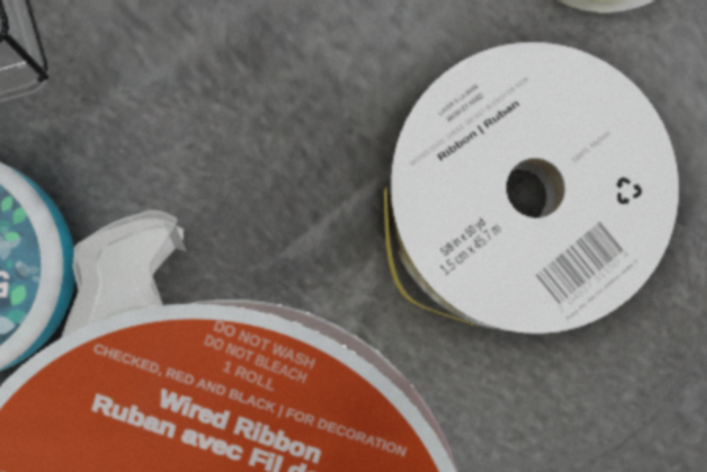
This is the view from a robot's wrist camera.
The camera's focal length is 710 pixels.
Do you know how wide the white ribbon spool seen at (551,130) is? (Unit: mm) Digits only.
99
